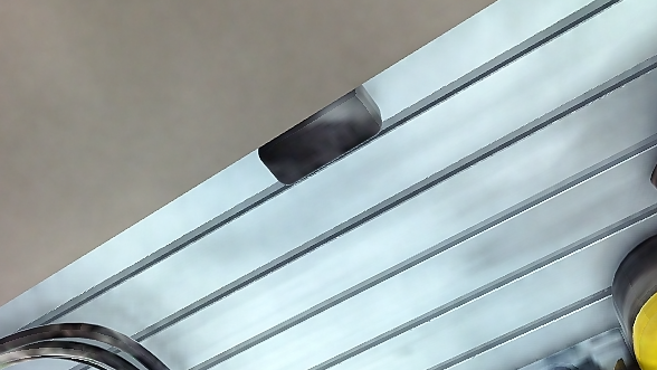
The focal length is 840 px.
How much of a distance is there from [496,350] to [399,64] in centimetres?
14.7

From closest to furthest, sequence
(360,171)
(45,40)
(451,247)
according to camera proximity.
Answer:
(45,40) → (360,171) → (451,247)

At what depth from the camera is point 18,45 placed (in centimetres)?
13.1

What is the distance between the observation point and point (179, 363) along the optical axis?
0.37 m

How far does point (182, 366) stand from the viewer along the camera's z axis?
36.7 cm

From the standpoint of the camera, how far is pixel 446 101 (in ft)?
0.97

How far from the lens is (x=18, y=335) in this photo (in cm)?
33.7

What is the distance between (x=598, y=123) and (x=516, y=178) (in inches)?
1.38

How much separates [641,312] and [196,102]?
0.23 meters

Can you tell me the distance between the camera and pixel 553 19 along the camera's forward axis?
28.0 cm

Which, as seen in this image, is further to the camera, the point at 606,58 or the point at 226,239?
the point at 226,239

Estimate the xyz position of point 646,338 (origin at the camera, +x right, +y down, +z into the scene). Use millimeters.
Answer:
(118, 57, 313)

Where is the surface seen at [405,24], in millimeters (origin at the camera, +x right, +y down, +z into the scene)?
(12, -25, 132)

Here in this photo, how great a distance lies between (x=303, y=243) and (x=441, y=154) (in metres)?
0.07

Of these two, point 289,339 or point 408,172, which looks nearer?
point 408,172

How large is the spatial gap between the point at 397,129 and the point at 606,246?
0.335ft

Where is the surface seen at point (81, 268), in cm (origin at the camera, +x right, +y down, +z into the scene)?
(-10.0, 3.4, 33.4)

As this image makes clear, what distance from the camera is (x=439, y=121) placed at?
0.30 meters

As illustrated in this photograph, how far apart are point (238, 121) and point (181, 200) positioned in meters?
0.18

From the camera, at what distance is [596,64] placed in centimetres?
29.0

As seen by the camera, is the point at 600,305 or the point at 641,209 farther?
the point at 600,305

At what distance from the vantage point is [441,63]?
288 millimetres

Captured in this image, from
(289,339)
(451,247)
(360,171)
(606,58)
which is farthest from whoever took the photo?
(289,339)
